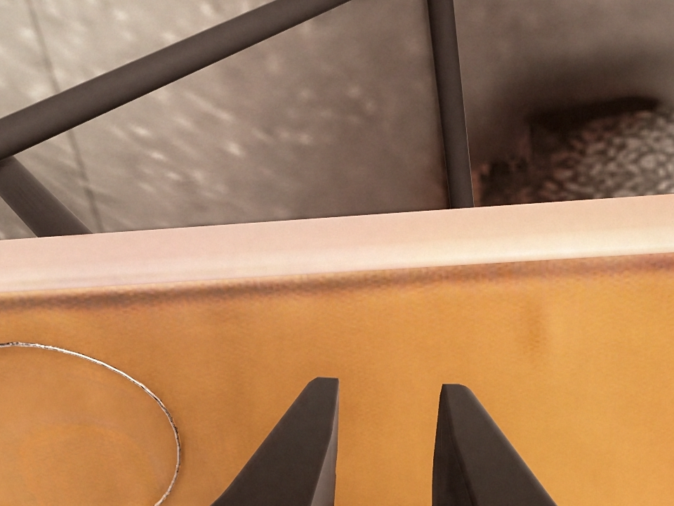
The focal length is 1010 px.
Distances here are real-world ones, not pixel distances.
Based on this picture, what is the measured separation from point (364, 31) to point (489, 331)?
1.977 ft

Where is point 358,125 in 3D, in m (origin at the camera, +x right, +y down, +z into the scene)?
(0.016, -0.098, 0.777)

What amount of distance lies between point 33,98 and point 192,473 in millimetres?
672

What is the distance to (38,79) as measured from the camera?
0.793 m

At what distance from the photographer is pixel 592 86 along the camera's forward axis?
2.412 feet

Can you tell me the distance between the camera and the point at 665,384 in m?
0.161

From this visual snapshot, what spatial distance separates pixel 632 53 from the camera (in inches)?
28.29

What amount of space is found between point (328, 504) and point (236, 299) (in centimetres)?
6.7

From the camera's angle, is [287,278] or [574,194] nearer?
[287,278]

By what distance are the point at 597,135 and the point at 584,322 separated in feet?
2.053

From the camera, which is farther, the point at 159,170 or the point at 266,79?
the point at 159,170

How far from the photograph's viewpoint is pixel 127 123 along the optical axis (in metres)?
0.802

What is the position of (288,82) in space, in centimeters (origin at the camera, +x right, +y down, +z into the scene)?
(-3.6, -12.9, 76.6)

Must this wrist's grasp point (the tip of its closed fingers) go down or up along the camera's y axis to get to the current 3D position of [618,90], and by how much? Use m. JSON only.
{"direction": "up", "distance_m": 0.139}

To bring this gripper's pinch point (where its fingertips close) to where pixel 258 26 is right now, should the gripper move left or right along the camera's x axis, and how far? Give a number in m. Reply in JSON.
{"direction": "left", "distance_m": 0.052}

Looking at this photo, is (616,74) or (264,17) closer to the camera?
(264,17)

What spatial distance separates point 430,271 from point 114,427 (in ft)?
0.218

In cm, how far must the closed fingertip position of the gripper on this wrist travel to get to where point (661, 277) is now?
5.6

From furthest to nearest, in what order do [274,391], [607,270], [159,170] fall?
[159,170]
[274,391]
[607,270]

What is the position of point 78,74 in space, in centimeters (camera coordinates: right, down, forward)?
(-19.9, -13.8, 78.6)

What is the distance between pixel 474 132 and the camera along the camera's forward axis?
0.767 meters

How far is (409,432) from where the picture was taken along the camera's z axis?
0.173 m

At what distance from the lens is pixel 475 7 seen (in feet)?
2.351

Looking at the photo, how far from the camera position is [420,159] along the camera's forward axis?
78.5cm

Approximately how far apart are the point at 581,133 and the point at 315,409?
0.686m

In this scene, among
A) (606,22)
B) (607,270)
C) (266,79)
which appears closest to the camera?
(607,270)

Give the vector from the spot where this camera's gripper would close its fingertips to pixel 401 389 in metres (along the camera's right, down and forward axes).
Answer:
(0.005, 0.003, 0.050)
